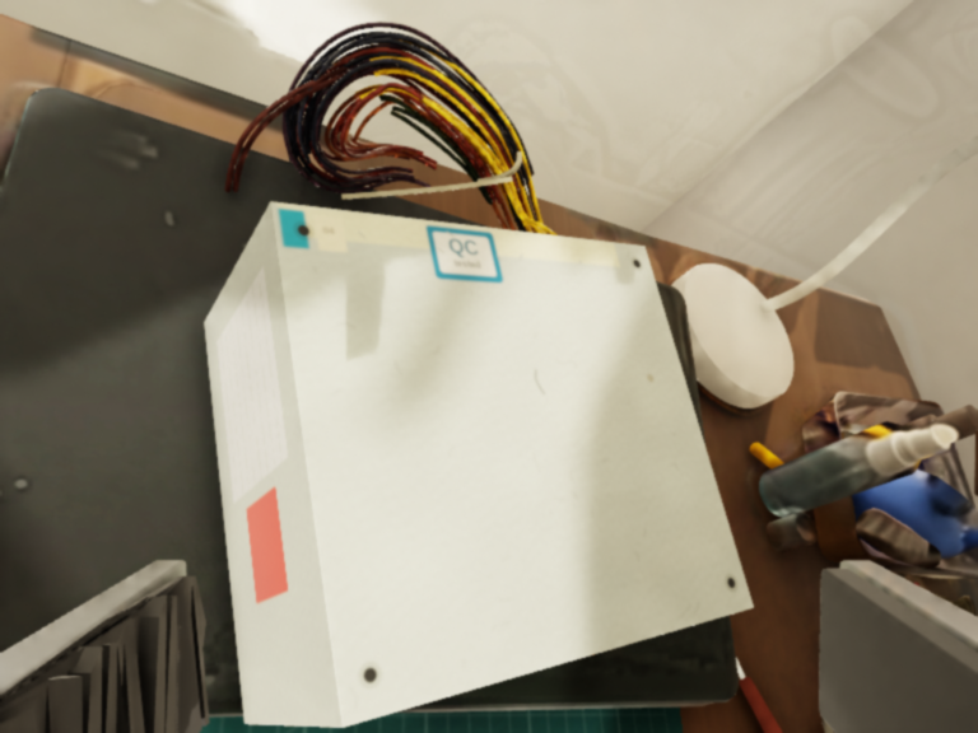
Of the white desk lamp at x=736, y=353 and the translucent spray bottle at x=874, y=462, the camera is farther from the white desk lamp.
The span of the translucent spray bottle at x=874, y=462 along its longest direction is 9 centimeters.
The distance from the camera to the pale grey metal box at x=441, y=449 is 22 centimeters.
